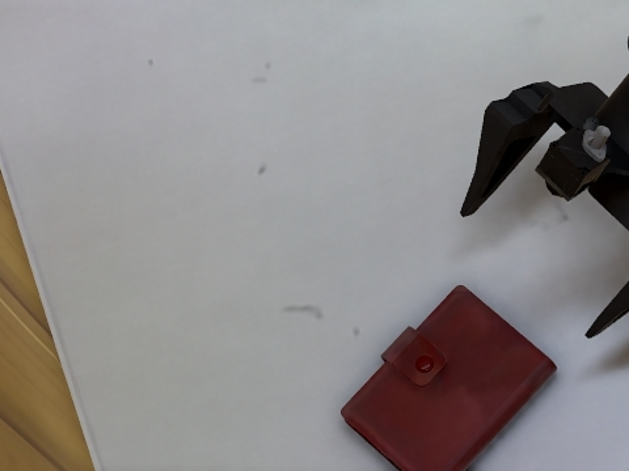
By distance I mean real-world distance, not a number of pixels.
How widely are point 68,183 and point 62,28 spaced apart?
0.109m

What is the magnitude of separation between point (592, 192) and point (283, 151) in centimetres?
24.5

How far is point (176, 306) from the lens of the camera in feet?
4.278

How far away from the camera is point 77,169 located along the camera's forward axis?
1.342 meters

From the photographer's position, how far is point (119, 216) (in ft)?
4.356

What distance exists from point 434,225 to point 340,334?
0.294 ft

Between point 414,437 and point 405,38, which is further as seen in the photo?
point 405,38

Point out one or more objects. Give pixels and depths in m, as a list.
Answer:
- red card holder (448, 386): 1.246 m

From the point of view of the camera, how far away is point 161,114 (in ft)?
4.417

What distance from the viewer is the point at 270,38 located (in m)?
1.353

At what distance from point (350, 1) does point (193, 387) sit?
271mm

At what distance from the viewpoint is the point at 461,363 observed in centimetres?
125.0

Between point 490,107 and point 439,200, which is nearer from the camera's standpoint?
point 490,107

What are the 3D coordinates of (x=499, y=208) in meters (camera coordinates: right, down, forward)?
(0.114, -0.017, 1.296)

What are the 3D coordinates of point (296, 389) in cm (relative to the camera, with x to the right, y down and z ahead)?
(-1.1, 9.3, 127.7)

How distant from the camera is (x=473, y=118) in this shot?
1.317 m

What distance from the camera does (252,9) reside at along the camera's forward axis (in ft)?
4.466
